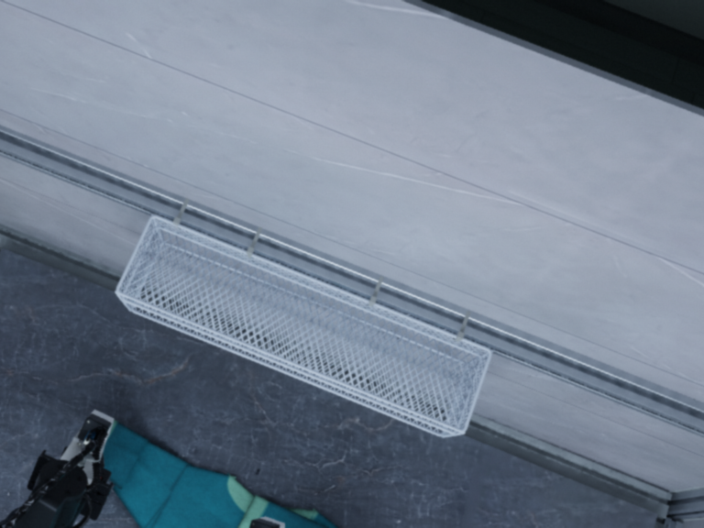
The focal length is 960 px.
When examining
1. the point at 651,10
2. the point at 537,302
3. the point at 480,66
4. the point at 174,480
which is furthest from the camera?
the point at 651,10

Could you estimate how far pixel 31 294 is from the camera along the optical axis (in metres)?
1.462

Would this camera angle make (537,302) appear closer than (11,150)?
Yes

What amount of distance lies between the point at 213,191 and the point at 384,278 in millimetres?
218

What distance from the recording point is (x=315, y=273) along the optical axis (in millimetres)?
1087

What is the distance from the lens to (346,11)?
647 millimetres

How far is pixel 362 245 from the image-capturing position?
103.2 centimetres

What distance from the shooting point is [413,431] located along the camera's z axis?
1.479 metres

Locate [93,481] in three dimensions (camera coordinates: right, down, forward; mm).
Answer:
(-318, 268, 1170)

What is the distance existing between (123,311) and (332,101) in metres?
0.809

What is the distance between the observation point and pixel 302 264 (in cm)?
108.8

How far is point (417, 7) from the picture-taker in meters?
0.616

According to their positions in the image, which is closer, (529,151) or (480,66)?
(480,66)

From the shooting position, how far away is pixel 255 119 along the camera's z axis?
845mm

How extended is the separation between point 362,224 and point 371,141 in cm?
18.3

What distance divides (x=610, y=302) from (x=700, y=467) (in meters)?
0.533

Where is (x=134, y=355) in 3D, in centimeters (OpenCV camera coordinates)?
(-33.3, 13.9, 145.6)
